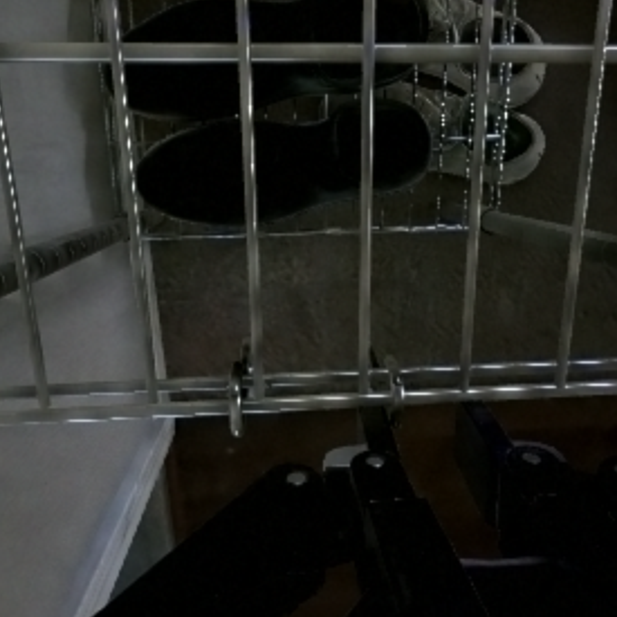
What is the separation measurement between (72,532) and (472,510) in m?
0.639

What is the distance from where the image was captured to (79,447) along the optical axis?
46.8 cm

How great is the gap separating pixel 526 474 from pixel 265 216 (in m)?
0.430

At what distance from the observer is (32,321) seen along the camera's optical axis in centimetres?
14.5

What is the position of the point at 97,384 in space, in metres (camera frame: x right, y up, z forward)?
(-0.067, -0.025, 0.172)

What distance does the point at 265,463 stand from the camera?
81.5cm

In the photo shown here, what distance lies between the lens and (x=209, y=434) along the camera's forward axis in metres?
0.798

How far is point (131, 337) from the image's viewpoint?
0.643 meters

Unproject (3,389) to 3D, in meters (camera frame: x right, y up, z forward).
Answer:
(-0.096, -0.026, 0.171)

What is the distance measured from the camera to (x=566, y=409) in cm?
82.0

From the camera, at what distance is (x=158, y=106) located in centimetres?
49.0

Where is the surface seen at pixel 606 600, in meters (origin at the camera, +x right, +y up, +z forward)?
(0.042, -0.042, 0.073)

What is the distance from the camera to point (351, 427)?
0.807m

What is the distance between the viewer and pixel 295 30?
1.458 ft
